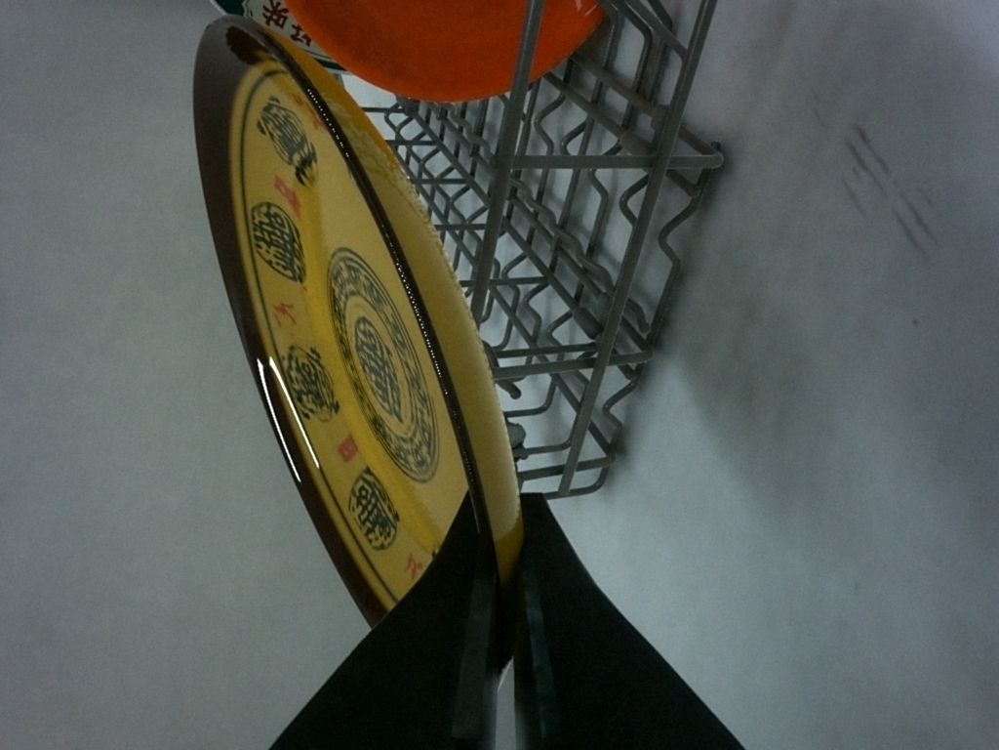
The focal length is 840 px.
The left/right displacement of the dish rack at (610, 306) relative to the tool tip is 5 centimetres to the right.
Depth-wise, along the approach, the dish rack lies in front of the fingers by 21 centimetres.
